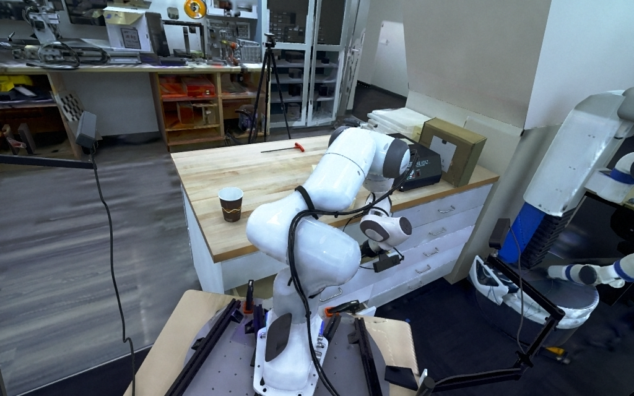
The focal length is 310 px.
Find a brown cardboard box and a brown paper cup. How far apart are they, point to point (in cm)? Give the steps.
Brown cardboard box: at (462, 142), depth ~ 148.5 cm
Brown paper cup: at (231, 214), depth ~ 112.1 cm
Offset in the image plane ~ 105.9 cm
Depth offset = 148.5 - 112.1 = 36.4 cm
Straight-line distance = sqrt(offset in the image plane**2 + depth offset**2) = sqrt(105.9**2 + 36.4**2) = 112.0 cm
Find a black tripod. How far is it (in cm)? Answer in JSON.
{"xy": [271, 44], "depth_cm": 249.8}
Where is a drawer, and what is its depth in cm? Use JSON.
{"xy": [436, 230], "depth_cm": 169.7}
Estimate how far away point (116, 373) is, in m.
1.483
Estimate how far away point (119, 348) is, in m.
1.585
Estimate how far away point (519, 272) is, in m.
0.877
